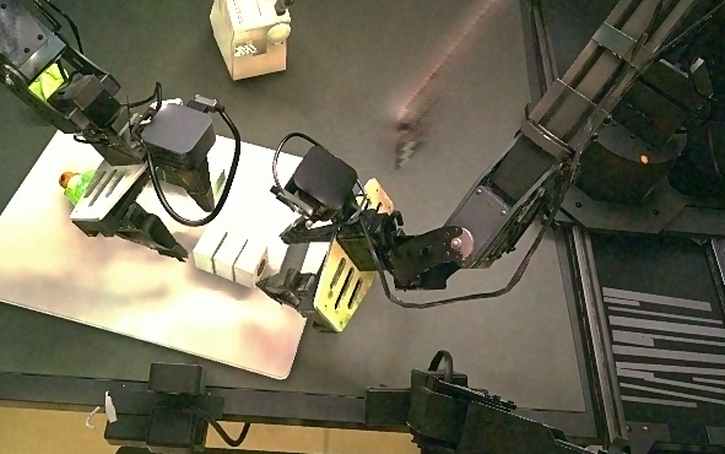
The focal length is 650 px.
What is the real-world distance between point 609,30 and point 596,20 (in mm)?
617

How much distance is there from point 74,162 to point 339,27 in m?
0.412

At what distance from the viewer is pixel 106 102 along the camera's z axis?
54.5 centimetres

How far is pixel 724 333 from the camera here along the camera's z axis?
0.738 m

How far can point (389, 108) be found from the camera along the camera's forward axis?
865 millimetres

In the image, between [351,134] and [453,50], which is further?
[453,50]

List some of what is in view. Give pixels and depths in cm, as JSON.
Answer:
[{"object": "white block", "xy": [248, 269], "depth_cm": 66.4}]

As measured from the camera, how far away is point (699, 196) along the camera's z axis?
79.9 cm

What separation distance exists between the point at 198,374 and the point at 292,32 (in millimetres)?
529

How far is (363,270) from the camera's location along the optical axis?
1.936 ft

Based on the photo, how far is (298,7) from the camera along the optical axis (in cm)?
95.4

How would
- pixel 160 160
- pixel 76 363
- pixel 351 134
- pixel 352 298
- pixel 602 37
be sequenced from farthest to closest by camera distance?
pixel 351 134, pixel 76 363, pixel 352 298, pixel 160 160, pixel 602 37

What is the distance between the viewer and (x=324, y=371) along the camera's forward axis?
65.9 centimetres

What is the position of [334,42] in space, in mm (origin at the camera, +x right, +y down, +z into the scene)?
(-40, -260, 923)

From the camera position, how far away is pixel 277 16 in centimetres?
78.0

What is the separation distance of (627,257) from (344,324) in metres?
0.395

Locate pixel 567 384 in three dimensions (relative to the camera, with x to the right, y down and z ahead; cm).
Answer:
(21.2, 16.4, 68.1)

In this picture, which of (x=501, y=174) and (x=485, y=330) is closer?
(x=501, y=174)
